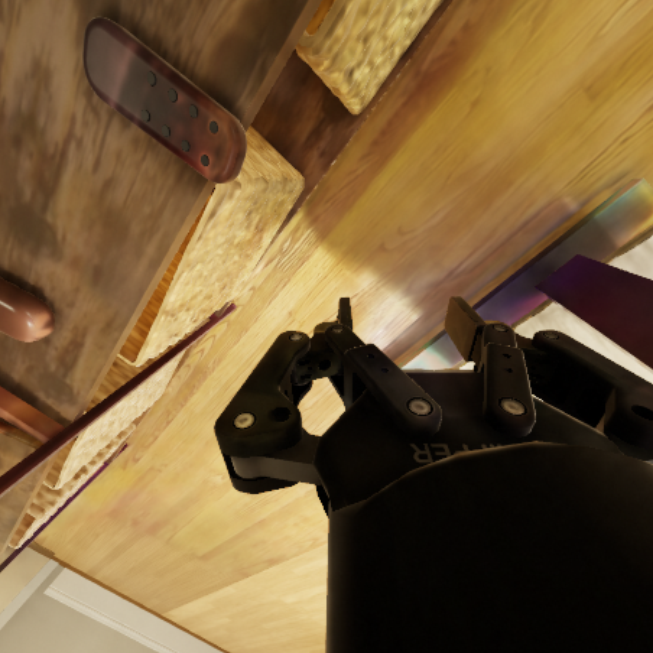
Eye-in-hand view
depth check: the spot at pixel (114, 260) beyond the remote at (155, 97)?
yes

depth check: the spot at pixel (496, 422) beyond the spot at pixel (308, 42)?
no

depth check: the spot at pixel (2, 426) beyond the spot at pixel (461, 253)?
no

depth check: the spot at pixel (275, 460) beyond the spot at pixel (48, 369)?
no

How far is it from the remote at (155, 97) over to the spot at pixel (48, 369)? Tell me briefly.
Roughly 34.6 cm.

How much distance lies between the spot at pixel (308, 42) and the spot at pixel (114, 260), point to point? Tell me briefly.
roughly 24.3 cm

